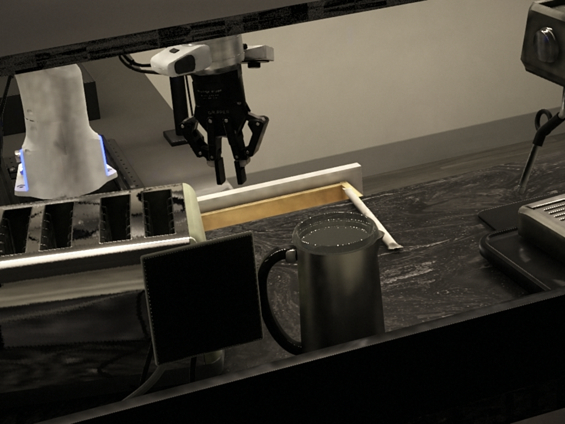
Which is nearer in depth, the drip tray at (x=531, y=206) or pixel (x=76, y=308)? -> Pixel (x=76, y=308).
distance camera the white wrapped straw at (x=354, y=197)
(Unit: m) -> Around 1.94 metres.
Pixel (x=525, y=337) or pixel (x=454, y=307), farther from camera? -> Pixel (x=454, y=307).
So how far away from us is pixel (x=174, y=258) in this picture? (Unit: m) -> Around 1.22 metres.
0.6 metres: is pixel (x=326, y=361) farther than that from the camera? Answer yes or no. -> Yes.
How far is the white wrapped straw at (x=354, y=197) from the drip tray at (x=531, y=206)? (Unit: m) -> Around 0.32 metres.
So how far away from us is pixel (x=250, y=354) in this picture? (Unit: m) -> Around 1.55 metres.
